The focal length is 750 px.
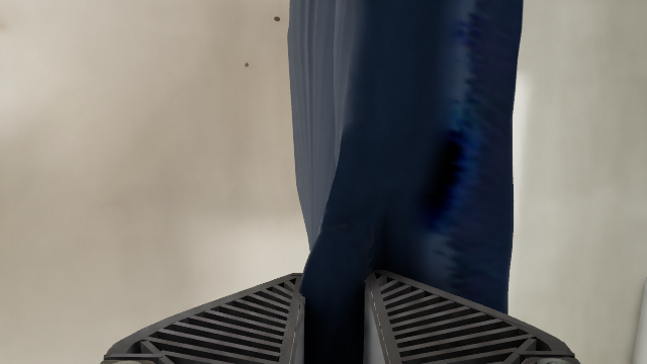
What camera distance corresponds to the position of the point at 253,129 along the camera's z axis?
1.471 ft

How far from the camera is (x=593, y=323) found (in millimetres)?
756

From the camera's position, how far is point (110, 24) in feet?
1.364

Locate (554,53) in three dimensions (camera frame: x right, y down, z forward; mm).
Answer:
(203, -113, 655)

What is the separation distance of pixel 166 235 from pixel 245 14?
0.469ft

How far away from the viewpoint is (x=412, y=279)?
5.32 inches

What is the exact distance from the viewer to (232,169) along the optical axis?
0.454 metres

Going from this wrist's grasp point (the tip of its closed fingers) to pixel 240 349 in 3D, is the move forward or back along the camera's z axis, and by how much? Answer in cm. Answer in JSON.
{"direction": "back", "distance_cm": 3.9}

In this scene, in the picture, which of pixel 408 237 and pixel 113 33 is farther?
pixel 113 33

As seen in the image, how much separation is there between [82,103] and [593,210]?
49.5cm

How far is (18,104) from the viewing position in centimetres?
42.1

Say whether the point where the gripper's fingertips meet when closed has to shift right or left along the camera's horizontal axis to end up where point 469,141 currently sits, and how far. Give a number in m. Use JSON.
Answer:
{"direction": "right", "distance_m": 0.023}

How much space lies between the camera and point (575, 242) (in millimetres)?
721

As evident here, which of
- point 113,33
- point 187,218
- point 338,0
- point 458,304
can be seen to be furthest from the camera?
point 187,218

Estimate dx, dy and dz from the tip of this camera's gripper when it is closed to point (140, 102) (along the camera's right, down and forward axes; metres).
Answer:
(-0.108, -0.075, 0.294)

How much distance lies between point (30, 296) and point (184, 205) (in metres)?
0.110

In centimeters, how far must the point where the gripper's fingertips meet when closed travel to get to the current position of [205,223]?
33.3

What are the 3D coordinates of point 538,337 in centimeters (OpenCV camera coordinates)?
(2.9, 2.1, 10.2)

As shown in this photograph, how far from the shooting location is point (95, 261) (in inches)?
18.06

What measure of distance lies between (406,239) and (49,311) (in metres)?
0.385

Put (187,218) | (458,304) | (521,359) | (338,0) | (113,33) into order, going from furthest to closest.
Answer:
(187,218)
(113,33)
(338,0)
(458,304)
(521,359)

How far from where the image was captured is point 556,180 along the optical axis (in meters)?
0.696

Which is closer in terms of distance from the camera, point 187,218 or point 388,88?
point 388,88

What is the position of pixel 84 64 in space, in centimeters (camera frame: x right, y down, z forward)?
(-13.5, -6.6, 42.0)

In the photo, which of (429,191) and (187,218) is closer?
(429,191)

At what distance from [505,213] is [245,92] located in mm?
322

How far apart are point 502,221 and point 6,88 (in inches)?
14.09
